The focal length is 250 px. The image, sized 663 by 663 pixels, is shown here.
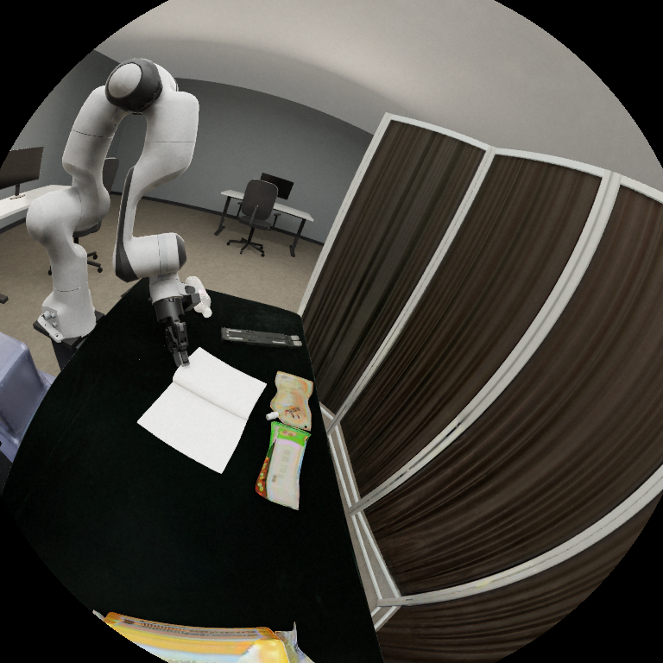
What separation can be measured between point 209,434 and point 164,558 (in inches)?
11.30

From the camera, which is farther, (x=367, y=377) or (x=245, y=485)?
(x=367, y=377)

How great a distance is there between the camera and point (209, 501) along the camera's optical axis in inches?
14.12

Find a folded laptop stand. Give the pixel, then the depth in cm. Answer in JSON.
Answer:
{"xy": [227, 332], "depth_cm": 76.4}

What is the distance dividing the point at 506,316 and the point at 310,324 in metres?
1.00

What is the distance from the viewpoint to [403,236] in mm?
1013

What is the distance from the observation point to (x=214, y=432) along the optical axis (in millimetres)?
484

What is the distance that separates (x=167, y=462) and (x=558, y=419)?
34.97 inches

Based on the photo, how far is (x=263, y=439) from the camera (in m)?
0.53

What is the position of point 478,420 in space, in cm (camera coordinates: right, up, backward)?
(45.0, -27.3, -65.6)

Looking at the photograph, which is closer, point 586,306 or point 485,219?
point 586,306

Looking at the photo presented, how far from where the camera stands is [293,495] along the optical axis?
420mm

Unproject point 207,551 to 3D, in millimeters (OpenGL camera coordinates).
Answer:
(-208, -369, -277)

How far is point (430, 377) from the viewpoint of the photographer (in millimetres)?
887

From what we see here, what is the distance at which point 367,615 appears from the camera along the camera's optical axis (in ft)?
0.82

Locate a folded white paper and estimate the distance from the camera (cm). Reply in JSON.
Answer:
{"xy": [212, 401], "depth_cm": 54.0}

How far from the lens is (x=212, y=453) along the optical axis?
1.451 feet

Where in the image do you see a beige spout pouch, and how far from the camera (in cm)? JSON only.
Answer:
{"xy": [284, 407], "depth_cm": 61.0}

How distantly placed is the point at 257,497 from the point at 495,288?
33.77 inches

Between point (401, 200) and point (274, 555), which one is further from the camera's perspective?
point (401, 200)
